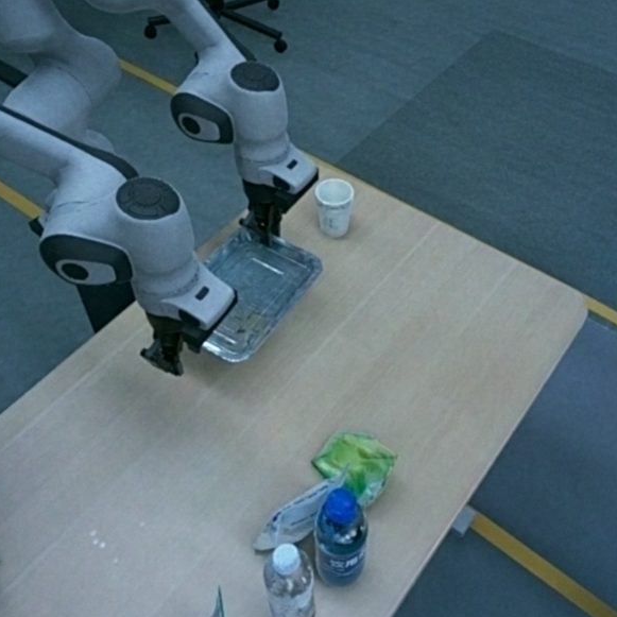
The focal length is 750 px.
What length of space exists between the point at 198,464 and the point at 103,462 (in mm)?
149

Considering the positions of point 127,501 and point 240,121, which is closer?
point 240,121

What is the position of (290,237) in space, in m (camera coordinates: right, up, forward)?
(-0.036, 0.144, 1.511)

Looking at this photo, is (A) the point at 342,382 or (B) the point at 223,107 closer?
(B) the point at 223,107

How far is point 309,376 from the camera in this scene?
1.302m

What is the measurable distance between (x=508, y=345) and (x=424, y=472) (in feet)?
0.975

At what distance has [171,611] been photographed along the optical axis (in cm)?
106.8

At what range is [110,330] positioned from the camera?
1.374 m

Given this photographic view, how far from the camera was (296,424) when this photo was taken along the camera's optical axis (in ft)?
4.083

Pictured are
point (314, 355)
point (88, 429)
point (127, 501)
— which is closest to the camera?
point (127, 501)

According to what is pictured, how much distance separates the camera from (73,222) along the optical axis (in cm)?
87.9

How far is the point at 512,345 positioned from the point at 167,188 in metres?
0.727

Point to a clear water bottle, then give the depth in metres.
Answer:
(281, 589), 0.902 metres

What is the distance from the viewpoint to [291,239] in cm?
150.7

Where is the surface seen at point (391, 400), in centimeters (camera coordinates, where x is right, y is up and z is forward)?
(14.0, -15.5, 126.7)

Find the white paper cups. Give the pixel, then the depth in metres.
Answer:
(338, 196), 1.497 metres

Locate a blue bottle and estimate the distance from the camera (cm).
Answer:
[330, 565], 101.6 cm

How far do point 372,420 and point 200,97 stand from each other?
0.581m

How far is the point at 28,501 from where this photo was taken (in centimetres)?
117.5

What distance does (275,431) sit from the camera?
4.058 feet

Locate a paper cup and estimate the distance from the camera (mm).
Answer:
[339, 225], 1479 mm
